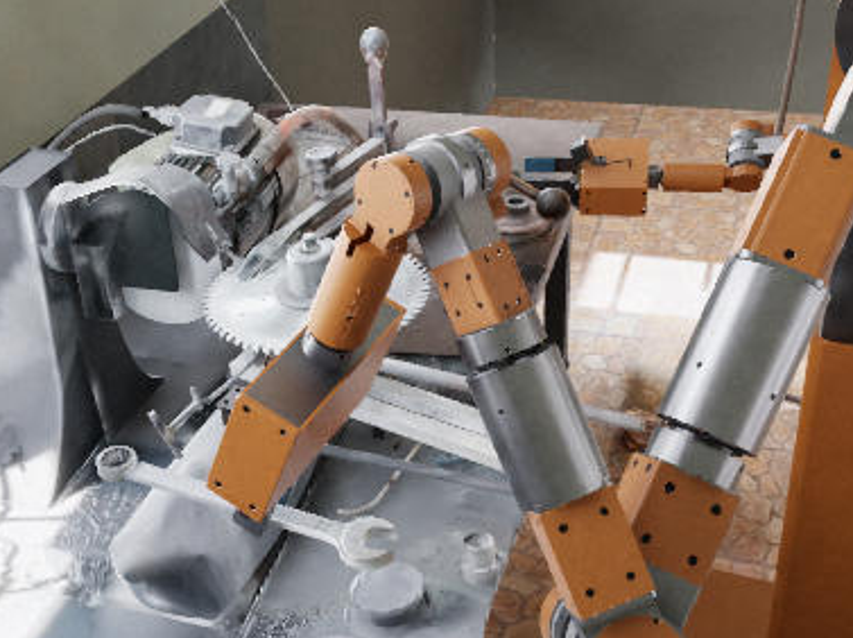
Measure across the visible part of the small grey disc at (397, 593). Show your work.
Actual size ≈ 6.7 cm
Opposite edges: (351, 593), (423, 593)
Size in pixels = 423 − 351 = 72 px
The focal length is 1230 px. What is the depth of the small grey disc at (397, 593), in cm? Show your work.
Distance = focal length × actual size ÷ size in pixels = 1230 × 6.7 ÷ 72 = 114.5 cm
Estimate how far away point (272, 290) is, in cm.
116.3
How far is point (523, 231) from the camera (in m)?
1.753
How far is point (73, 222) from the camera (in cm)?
122.6
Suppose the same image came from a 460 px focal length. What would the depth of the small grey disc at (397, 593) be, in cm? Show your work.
Distance = focal length × actual size ÷ size in pixels = 460 × 6.7 ÷ 72 = 42.8 cm
